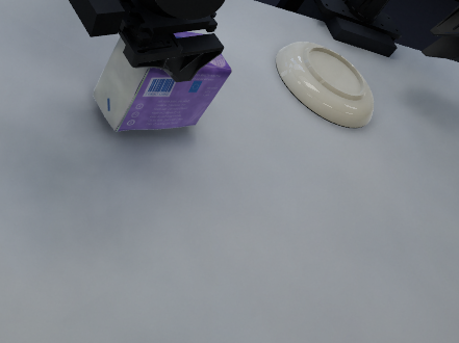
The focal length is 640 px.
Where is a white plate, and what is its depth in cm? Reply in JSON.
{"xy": [321, 78], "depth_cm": 94.8}
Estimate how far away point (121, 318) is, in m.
0.544
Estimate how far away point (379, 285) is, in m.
0.744
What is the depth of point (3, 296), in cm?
50.5
